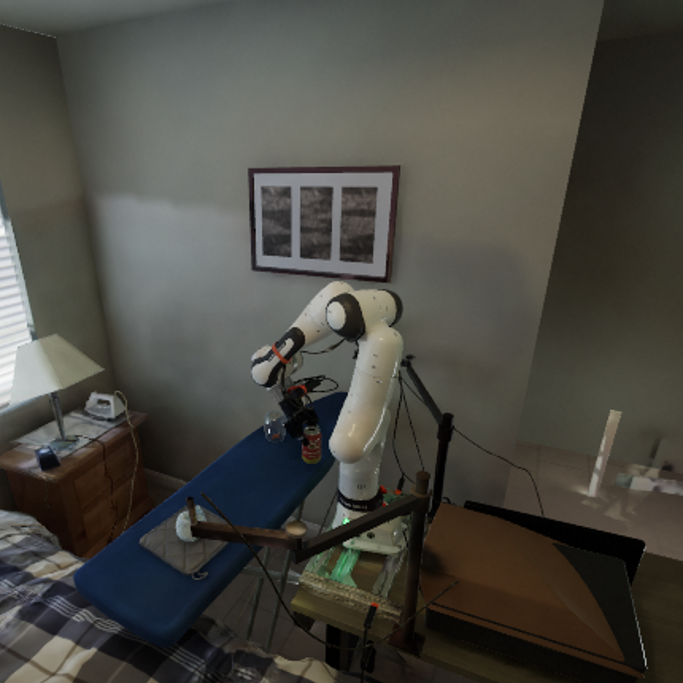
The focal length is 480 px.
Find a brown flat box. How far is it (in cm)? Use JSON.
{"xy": [551, 588], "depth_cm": 105.2}
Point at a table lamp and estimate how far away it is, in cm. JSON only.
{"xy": [43, 370], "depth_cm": 203.5}
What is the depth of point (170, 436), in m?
2.911
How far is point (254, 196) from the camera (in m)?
2.067
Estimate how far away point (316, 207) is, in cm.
195.5
